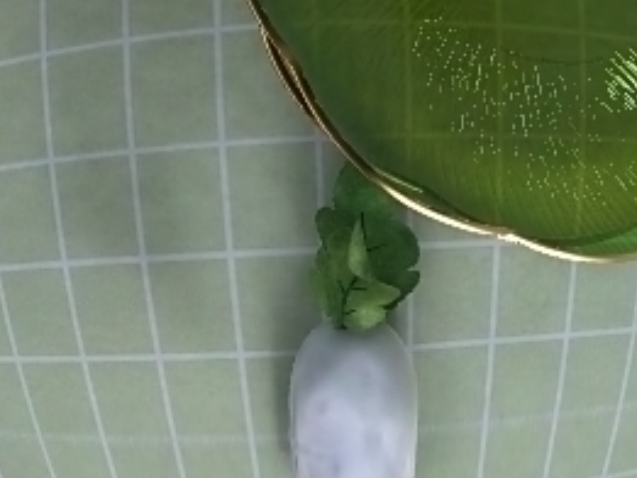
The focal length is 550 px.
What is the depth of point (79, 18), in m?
0.19
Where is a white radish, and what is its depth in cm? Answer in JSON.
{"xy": [350, 464], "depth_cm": 20.4}
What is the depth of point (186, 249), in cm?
22.8
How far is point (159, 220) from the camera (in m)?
0.22
